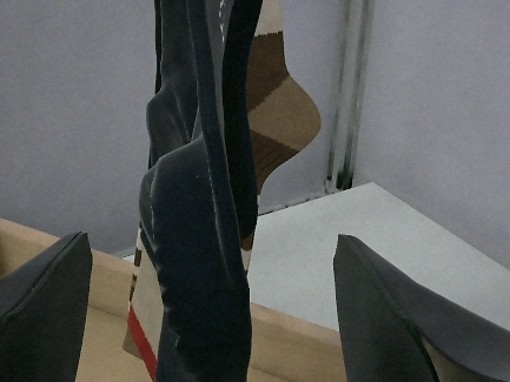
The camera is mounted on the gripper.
Of the navy sock located at [174, 200] and the point at [171, 104], the one with less distance to the fingertips is the navy sock located at [174, 200].
The horizontal offset in the image from the tool tip to the point at [147, 202] is 0.8 inches to the left.
Counting only the direction the gripper points, the point at [147, 202] is ahead of the jaw tips by 1.5 inches.
